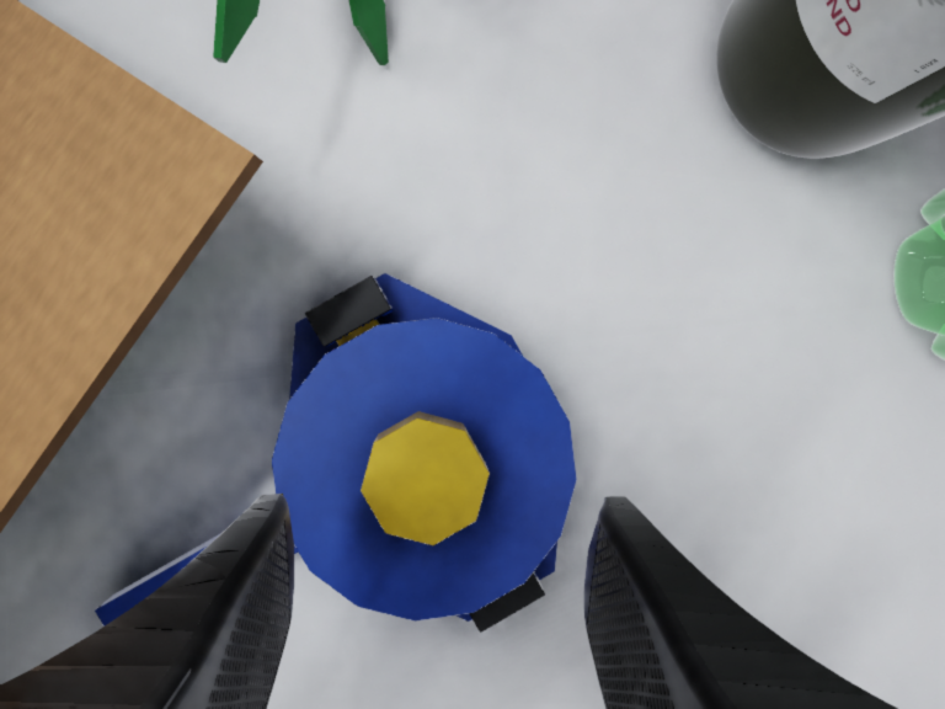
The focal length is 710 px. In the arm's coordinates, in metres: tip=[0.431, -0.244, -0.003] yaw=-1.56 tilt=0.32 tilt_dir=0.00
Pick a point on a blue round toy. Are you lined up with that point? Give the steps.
Blue round toy: pixel (384, 502)
Spot straight below the gripper: (440, 502)
Offset right in the image ≈ -0.012 m
Offset up in the image ≈ 0.000 m
Image right, in the arm's axes = (cos(yaw), sin(yaw)) = (cos(-1.56), sin(-1.56)) = (0.011, -1.000)
Image up, in the arm's axes = (-sin(yaw), cos(yaw)) = (1.000, 0.011)
Move = offset right × image right + offset up × image up = -0.012 × (0.011, -1.000) + 0.000 × (1.000, 0.011) = (0.000, 0.012) m
Goal = tip + move = (0.431, -0.244) + (0.000, 0.012) = (0.431, -0.232) m
Distance to move = √(0.000² + 0.012²) = 0.012 m
Lined up (within 0.02 m)? 0.012 < 0.02, so yes
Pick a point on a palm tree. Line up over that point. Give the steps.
Palm tree: pixel (229, 31)
Spot straight below the gripper: (440, 502)
Offset right in the image ≈ -0.048 m
Offset up in the image ≈ 0.100 m
Image right, in the arm's axes = (cos(yaw), sin(yaw)) = (cos(-1.56), sin(-1.56)) = (0.011, -1.000)
Image up, in the arm's axes = (-sin(yaw), cos(yaw)) = (1.000, 0.011)
Move = offset right × image right + offset up × image up = -0.048 × (0.011, -1.000) + 0.100 × (1.000, 0.011) = (0.099, 0.049) m
Goal = tip + move = (0.431, -0.244) + (0.099, 0.049) = (0.530, -0.195) m
Distance to move = √(0.099² + 0.049²) = 0.110 m
Lined up to begin with (within 0.02 m)? 0.110 ≥ 0.02, so no
